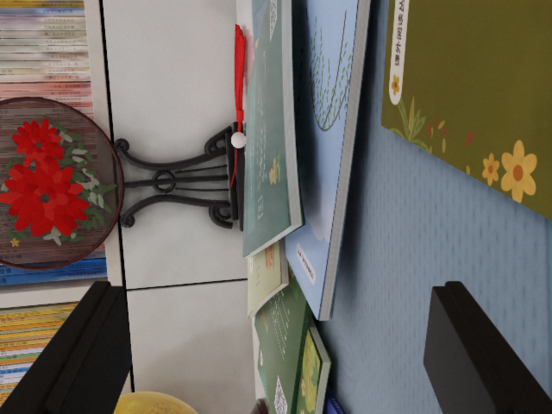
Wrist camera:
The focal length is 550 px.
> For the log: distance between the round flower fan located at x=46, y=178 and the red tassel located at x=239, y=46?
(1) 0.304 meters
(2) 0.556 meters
(1)
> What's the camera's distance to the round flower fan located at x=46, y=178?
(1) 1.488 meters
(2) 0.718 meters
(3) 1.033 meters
(2)
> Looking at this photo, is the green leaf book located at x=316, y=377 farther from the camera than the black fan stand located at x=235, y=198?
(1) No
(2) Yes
(1)
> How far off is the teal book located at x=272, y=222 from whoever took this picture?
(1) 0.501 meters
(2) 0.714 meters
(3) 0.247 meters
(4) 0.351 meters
(4)
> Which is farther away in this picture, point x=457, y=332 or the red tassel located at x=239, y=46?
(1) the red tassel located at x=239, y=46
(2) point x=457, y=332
(1)
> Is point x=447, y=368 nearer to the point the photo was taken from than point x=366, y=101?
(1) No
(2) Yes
(2)
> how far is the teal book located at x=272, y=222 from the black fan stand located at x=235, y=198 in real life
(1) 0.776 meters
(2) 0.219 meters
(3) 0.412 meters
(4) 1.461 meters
(3)
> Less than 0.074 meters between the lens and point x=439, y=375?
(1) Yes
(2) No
(2)
